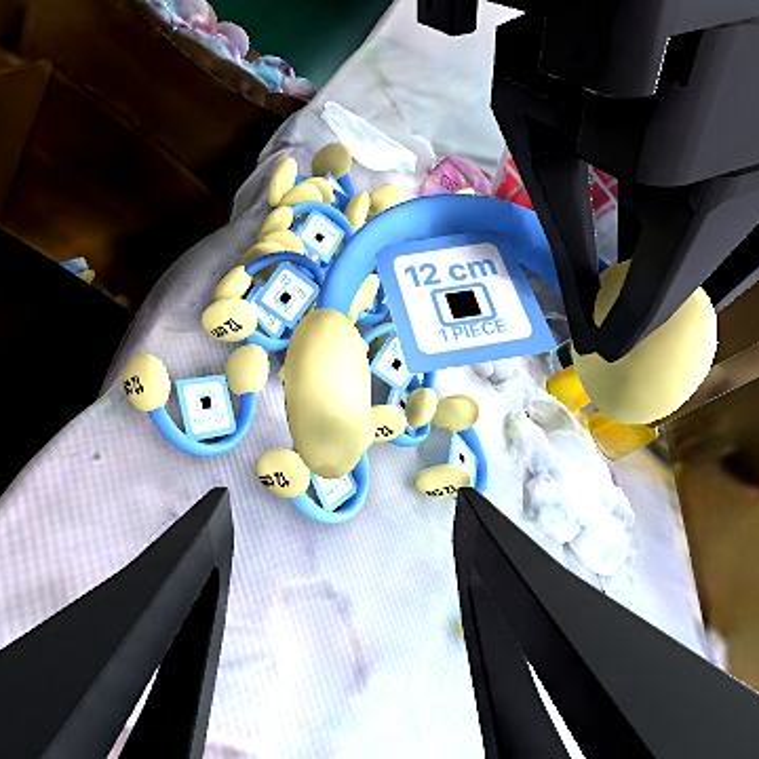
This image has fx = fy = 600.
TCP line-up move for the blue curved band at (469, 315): Right by 3.6 centimetres; up by 1.1 centimetres.
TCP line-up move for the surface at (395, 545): Right by 5.0 centimetres; down by 30.2 centimetres.
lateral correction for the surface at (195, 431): Left.
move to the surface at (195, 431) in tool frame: Left by 10.7 centimetres; down by 17.6 centimetres; forward by 27.2 centimetres.
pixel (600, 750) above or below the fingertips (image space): Below.
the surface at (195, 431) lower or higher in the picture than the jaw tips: Higher.
